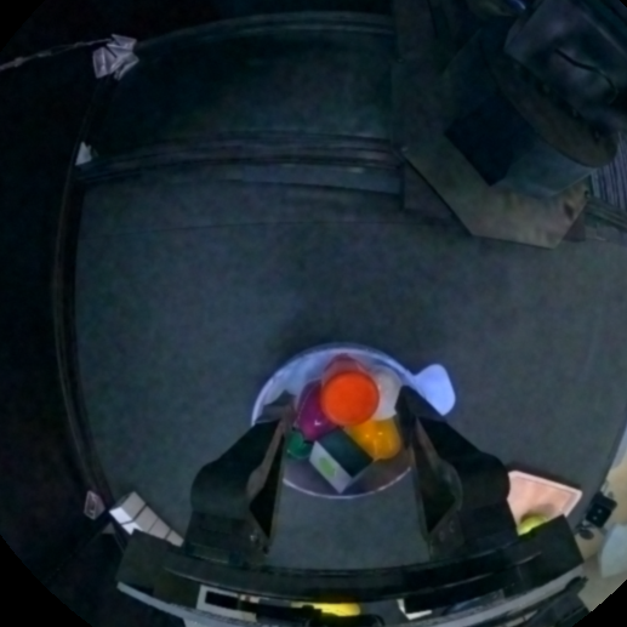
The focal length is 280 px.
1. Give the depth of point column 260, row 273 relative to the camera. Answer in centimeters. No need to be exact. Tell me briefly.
Looks like 22 cm.
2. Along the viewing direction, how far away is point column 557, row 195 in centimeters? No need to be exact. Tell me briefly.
Maybe 16 cm.
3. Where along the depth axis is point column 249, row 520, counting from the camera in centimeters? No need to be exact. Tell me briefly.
Approximately 8 cm.
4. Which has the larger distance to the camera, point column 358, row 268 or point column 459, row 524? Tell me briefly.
It would be point column 358, row 268.
